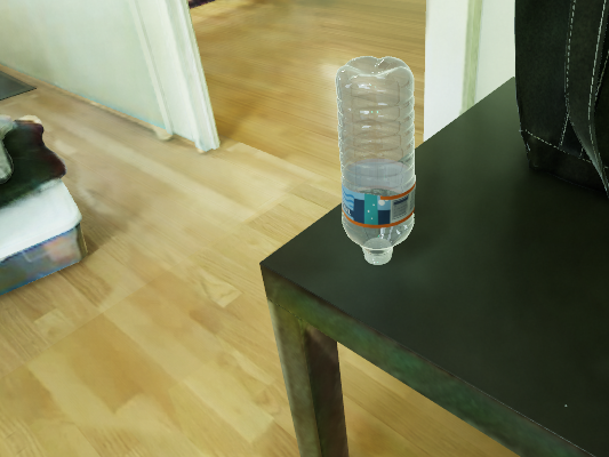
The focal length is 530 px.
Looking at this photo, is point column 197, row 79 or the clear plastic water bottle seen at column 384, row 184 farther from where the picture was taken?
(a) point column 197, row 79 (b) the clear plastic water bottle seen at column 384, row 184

a

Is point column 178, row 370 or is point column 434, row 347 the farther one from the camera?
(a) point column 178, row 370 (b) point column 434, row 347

a

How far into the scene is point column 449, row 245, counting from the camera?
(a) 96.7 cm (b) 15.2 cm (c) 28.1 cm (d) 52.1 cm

d

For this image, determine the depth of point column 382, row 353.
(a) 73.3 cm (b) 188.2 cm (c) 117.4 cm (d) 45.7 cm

d

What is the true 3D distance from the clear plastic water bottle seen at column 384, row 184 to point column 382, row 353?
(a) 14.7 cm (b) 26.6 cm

a

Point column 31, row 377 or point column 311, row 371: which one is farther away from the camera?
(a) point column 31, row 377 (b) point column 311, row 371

a

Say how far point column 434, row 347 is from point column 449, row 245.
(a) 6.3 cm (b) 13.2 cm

b

